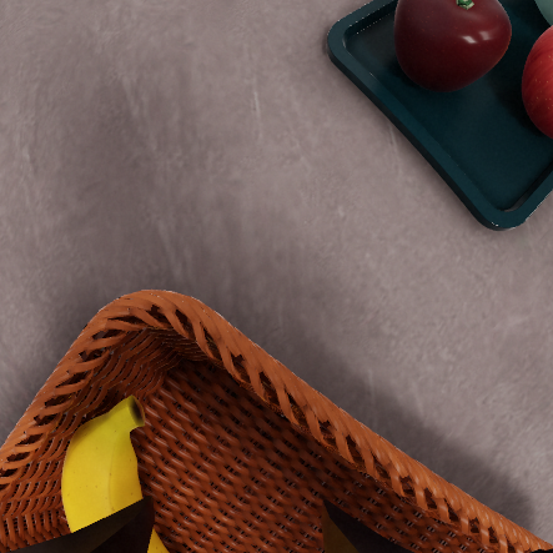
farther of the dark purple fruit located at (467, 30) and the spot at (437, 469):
spot at (437, 469)
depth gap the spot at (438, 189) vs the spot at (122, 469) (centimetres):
5.2
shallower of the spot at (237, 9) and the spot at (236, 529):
spot at (236, 529)
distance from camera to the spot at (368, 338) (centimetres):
20.4
